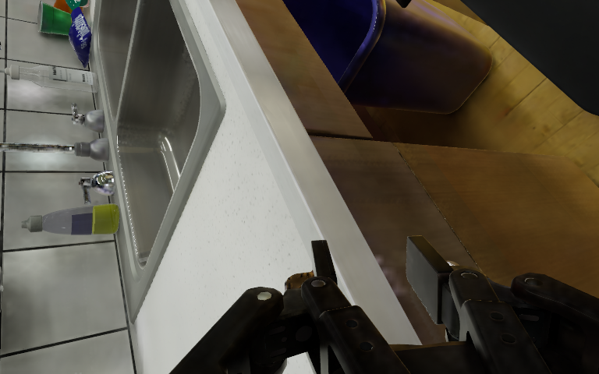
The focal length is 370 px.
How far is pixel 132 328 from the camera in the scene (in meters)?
0.713

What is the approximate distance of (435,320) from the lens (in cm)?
13.9

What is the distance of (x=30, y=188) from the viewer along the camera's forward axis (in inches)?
32.32

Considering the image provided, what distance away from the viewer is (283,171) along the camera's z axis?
0.281 m

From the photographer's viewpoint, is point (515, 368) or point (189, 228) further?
point (189, 228)

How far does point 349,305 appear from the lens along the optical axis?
0.365 ft

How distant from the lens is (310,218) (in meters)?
0.254

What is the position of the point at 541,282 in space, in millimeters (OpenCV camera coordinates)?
(78, 31, 119)

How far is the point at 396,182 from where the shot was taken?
1.283 feet

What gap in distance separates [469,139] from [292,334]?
1.074 meters

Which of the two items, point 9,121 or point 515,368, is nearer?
point 515,368

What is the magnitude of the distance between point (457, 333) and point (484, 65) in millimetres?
1021

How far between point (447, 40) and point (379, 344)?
896 mm

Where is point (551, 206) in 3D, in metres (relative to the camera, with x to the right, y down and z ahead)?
(0.374, 0.030, 0.550)

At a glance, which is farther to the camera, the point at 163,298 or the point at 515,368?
the point at 163,298

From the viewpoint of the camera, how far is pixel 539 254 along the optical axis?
0.437 metres

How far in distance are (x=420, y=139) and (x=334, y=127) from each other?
34.04 inches
